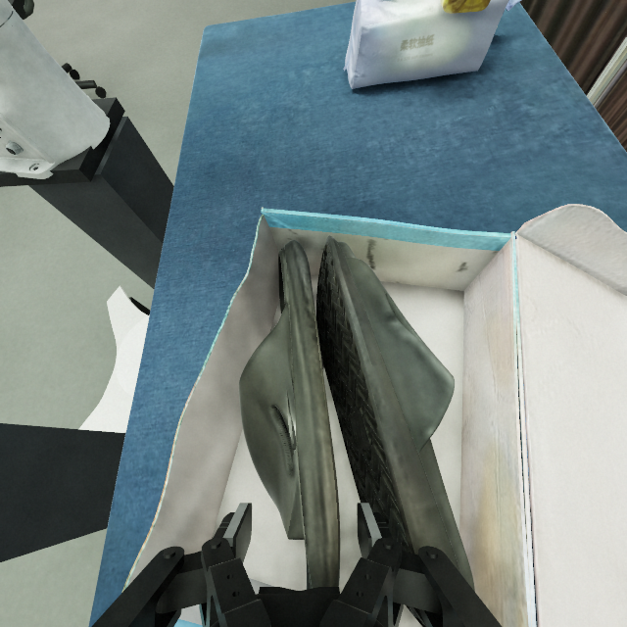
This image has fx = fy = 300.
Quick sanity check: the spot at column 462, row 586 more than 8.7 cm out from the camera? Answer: Yes.
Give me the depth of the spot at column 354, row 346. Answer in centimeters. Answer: The camera is 19.9 cm from the spot at column 354, row 346.
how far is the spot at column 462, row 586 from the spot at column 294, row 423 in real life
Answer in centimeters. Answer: Approximately 10.1 cm.
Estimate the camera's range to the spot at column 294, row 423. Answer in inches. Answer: Estimated at 7.0 in.
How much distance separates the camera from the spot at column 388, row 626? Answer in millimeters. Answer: Estimated at 112 mm.
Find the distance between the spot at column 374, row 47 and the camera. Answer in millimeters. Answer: That's 416 mm.
